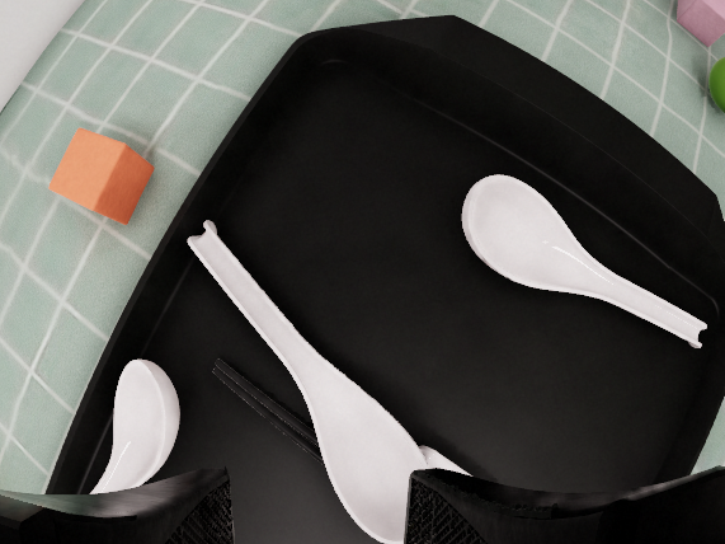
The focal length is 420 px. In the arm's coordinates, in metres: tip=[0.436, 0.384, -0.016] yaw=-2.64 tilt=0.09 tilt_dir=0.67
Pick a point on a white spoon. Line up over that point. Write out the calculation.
White spoon: pixel (345, 412)
Where the gripper would land: (337, 434)
Offset right in the image ≈ 0.003 m
Offset up in the image ≈ 0.010 m
Image right, in the arm's axes = (cos(yaw), sin(yaw)) = (cos(-2.64), sin(-2.64)) = (-0.877, -0.481)
Image up, in the arm's axes = (-sin(yaw), cos(yaw)) = (0.481, -0.877)
Move = offset right × image right + offset up × image up = 0.003 × (-0.877, -0.481) + 0.010 × (0.481, -0.877) = (0.002, -0.010) m
New position = tip + move = (0.436, 0.384) + (0.002, -0.010) = (0.438, 0.374) m
Length of the move = √(0.002² + (-0.010)²) = 0.010 m
Lined up before moving (within 0.02 m)? 0.010 < 0.02, so yes
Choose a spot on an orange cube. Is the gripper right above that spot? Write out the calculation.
Orange cube: pixel (103, 163)
Where the gripper would land: (337, 434)
Offset right in the image ≈ -0.102 m
Offset up in the image ≈ 0.116 m
Image right, in the arm's axes = (cos(yaw), sin(yaw)) = (cos(-2.64), sin(-2.64)) = (-0.877, -0.481)
Image up, in the arm's axes = (-sin(yaw), cos(yaw)) = (0.481, -0.877)
Move = offset right × image right + offset up × image up = -0.102 × (-0.877, -0.481) + 0.116 × (0.481, -0.877) = (0.145, -0.053) m
New position = tip + move = (0.436, 0.384) + (0.145, -0.053) = (0.581, 0.331) m
Length of the move = √(0.145² + (-0.053)²) = 0.154 m
Lined up (within 0.02 m)? 0.154 ≥ 0.02, so no
